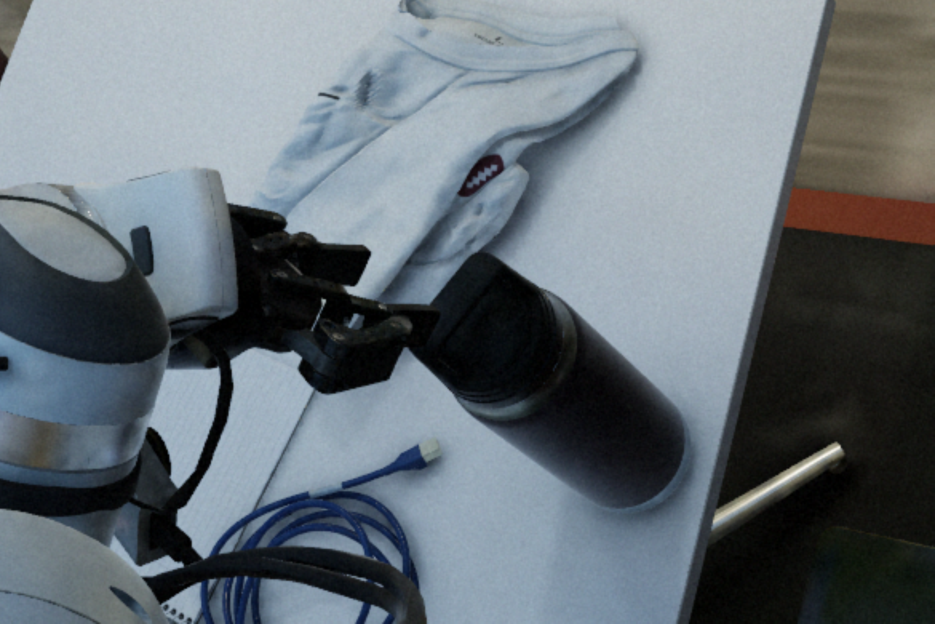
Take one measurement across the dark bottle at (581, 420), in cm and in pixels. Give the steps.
Physical span ≈ 8.3 cm
Endpoints: (543, 468), (629, 362)
Span in pixels = √((629 − 543)² + (468 − 362)²) = 136 px
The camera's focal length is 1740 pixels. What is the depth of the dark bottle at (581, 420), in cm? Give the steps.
Depth = focal length × physical span / span in pixels = 1740 × 8.3 / 136 = 106.2 cm
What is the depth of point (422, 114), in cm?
128.2
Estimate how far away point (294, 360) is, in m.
1.323
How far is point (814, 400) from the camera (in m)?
1.855
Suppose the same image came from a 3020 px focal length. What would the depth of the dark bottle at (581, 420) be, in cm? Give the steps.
Depth = focal length × physical span / span in pixels = 3020 × 8.3 / 136 = 184.3 cm
